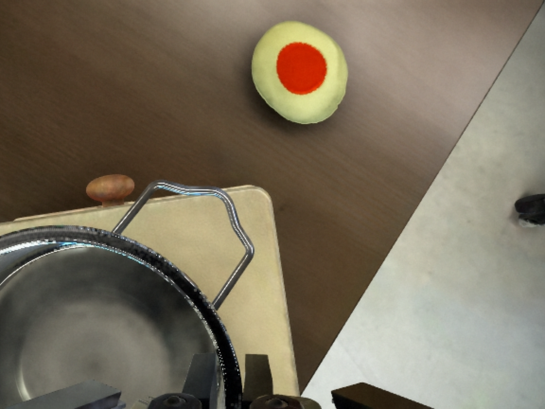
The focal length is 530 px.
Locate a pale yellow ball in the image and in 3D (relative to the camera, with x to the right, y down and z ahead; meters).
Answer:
(305, 85), at (0.017, -0.062, 0.279)

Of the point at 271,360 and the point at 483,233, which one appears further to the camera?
the point at 483,233

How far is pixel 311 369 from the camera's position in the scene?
324mm

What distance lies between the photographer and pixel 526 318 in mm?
1083

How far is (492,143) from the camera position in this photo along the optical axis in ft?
3.452

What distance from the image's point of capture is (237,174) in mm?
313

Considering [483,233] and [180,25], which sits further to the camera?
[483,233]

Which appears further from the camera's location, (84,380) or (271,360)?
(271,360)

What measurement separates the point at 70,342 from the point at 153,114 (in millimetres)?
168

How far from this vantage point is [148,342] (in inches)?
6.79

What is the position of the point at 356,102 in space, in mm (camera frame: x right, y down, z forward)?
(49, -60, 315)

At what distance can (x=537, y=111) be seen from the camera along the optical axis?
1.053 meters

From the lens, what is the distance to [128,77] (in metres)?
0.306

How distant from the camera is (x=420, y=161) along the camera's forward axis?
31.9 centimetres

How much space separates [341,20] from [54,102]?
17.5cm

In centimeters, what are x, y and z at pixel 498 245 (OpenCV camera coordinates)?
(44.6, 8.2, 106.8)

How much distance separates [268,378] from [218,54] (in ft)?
0.714

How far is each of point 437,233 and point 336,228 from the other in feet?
2.605
